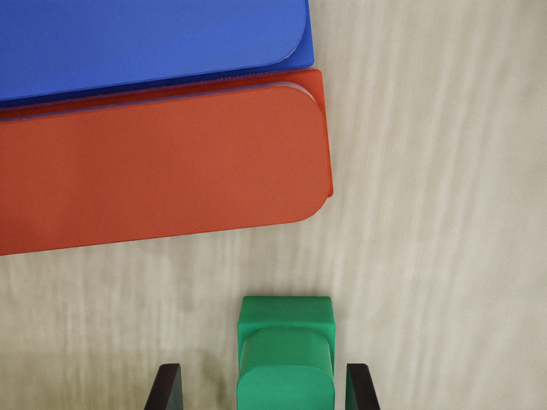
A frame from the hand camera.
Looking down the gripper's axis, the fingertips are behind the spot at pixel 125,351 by twenty-five millimetres.
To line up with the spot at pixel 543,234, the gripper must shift right.
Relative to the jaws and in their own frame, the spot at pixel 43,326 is eighty-two millimetres left, five millimetres up and twenty-six millimetres forward.
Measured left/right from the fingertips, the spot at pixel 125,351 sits fifty-three millimetres left.
